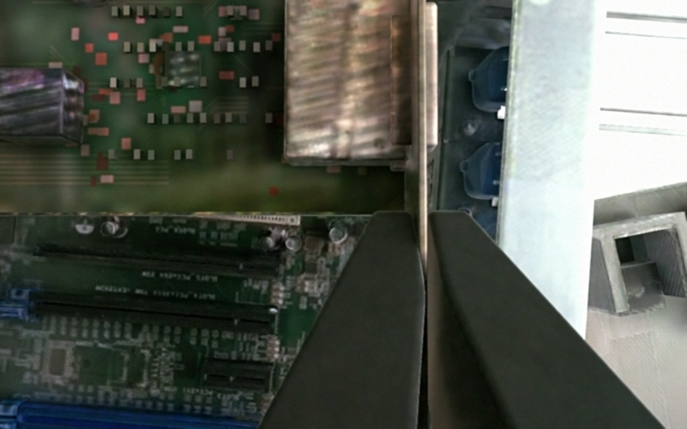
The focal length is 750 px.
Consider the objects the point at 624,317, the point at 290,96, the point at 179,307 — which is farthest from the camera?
the point at 624,317

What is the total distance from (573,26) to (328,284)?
165mm

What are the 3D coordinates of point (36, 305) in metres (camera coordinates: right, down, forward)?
(-0.110, 0.033, 0.267)

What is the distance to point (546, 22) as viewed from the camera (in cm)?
13.0

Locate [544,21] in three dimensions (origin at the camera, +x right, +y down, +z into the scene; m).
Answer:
(0.035, -0.034, 0.130)

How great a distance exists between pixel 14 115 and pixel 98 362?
0.700 feet

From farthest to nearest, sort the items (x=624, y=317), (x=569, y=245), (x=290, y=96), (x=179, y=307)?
1. (x=624, y=317)
2. (x=179, y=307)
3. (x=569, y=245)
4. (x=290, y=96)

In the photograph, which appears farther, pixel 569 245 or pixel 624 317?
pixel 624 317

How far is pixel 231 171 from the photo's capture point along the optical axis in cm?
8.7

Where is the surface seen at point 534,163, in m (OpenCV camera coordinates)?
(0.033, -0.009, 0.129)

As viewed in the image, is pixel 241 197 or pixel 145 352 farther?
pixel 145 352

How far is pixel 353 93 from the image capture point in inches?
3.14

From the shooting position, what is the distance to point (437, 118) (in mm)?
81

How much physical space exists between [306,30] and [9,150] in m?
0.038

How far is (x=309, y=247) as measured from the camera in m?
0.275

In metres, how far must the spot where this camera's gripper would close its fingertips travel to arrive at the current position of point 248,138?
0.023

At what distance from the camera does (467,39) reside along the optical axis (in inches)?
6.58

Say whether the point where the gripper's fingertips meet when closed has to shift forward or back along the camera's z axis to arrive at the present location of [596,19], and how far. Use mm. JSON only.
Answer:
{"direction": "forward", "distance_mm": 48}

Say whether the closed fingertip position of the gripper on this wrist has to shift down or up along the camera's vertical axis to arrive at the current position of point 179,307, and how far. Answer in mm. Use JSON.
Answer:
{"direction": "down", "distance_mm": 29}

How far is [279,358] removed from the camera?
276 millimetres

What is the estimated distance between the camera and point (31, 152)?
0.087m

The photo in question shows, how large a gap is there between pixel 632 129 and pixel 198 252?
0.187 meters

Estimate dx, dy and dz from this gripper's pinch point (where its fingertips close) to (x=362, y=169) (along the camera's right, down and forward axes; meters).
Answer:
(-0.005, -0.009, 0.005)

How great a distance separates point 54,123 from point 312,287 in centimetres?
20.1

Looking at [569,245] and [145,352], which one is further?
[145,352]

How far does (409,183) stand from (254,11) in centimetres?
2.8

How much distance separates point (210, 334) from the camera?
276 mm
